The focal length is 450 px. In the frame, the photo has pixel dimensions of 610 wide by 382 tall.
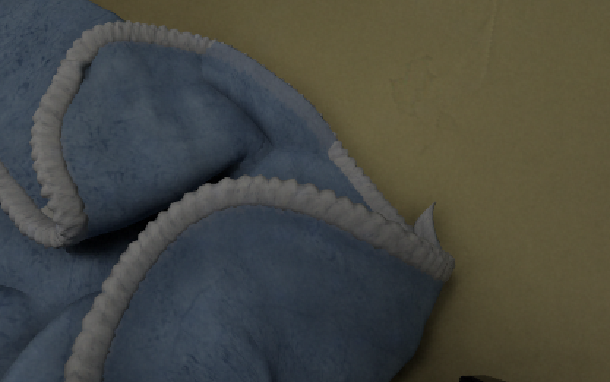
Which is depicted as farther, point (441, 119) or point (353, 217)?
point (441, 119)

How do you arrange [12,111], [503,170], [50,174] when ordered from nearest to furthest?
[50,174] → [12,111] → [503,170]

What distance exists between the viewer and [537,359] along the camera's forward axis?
0.17 m

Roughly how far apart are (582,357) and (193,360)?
129 millimetres

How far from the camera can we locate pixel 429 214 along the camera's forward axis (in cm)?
17.7

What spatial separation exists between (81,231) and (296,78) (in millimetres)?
117

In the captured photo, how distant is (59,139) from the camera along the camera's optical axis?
13.3 cm

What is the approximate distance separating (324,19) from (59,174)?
0.15 metres

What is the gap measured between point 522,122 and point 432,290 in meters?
0.10

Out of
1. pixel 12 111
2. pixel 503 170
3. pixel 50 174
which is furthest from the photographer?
pixel 503 170

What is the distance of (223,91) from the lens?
0.590ft

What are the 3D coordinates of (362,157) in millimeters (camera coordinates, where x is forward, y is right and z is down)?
(196, 23, -15)

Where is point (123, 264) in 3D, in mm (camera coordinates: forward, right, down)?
(129, -53, 21)

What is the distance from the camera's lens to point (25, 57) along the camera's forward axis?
172mm

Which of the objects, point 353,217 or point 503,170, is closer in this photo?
point 353,217

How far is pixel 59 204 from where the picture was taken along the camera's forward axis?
12.9 cm

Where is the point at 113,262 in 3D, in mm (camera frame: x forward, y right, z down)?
(162, -70, 26)

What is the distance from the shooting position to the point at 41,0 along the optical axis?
18.1 cm

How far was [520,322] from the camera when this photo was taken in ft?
0.58

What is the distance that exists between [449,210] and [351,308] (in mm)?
69

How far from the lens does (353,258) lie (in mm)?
144

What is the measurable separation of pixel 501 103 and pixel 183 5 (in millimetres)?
158

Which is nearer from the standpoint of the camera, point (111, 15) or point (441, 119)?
point (111, 15)
